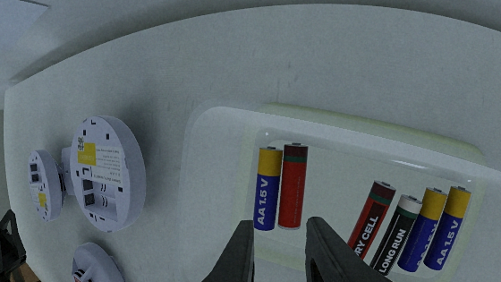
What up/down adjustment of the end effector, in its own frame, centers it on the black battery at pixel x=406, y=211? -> down: 13 millimeters
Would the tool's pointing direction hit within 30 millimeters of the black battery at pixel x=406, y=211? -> nope
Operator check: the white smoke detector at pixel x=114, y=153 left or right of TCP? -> left
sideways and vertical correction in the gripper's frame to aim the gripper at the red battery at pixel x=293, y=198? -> right: 12 millimeters, down: 19 millimeters
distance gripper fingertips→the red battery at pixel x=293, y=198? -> 47 millimeters
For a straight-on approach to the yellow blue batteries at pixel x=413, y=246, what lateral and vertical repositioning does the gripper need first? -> right: 79 millimeters, down: 31 millimeters
